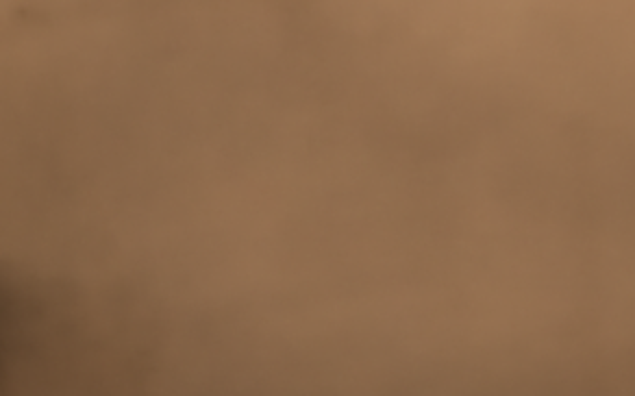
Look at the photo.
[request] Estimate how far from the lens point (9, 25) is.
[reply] Roughly 10.2 centimetres
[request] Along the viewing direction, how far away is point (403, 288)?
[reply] Roughly 12.3 centimetres
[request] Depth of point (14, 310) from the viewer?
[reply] Roughly 12.0 centimetres
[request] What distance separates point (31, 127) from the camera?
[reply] Roughly 10.8 centimetres
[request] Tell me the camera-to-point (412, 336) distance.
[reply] Roughly 12.7 centimetres
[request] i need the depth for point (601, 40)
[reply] Roughly 10.9 centimetres
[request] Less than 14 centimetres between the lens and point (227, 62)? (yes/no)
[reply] Yes
